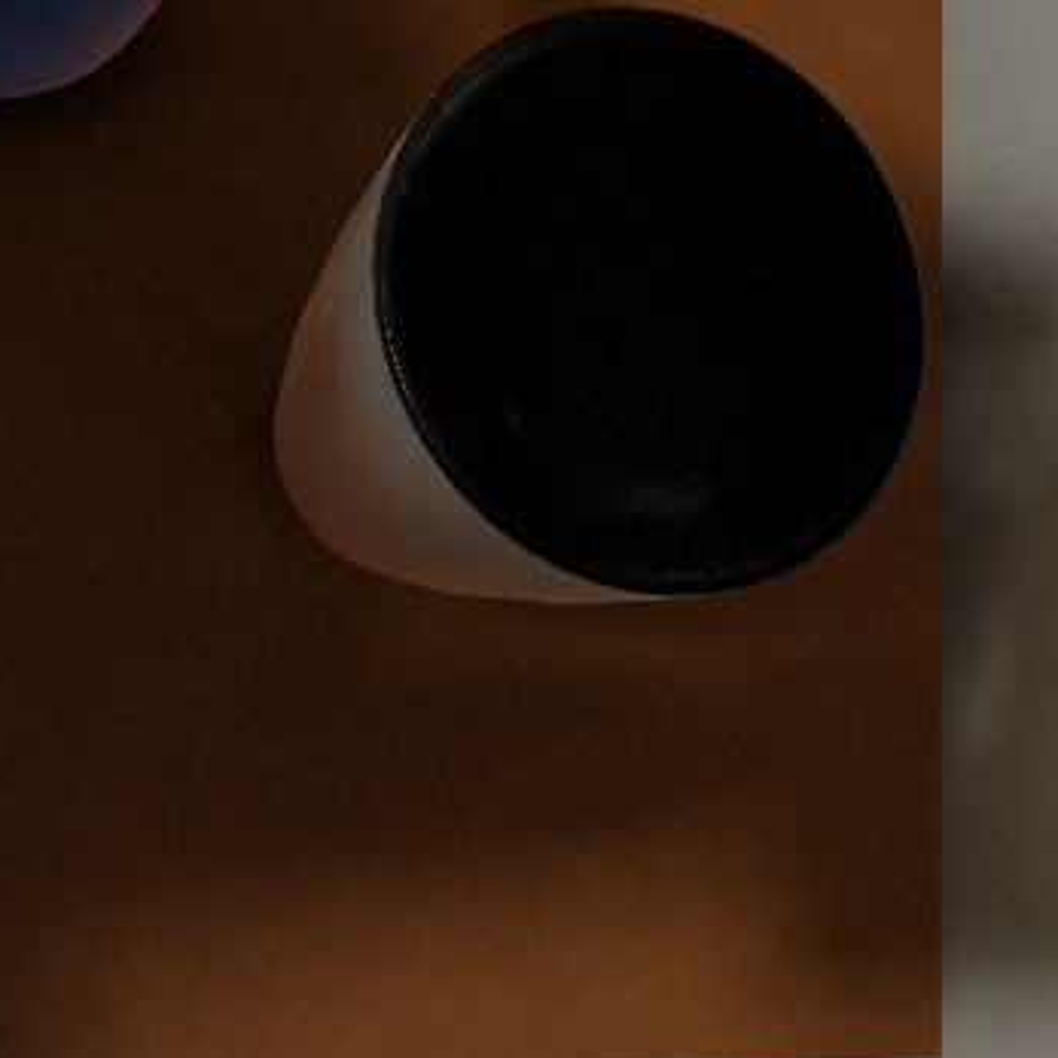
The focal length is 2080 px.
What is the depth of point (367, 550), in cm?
37.1
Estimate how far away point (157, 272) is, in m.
0.408
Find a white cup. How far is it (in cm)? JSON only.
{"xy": [654, 288], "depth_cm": 39.0}
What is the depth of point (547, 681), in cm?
43.6
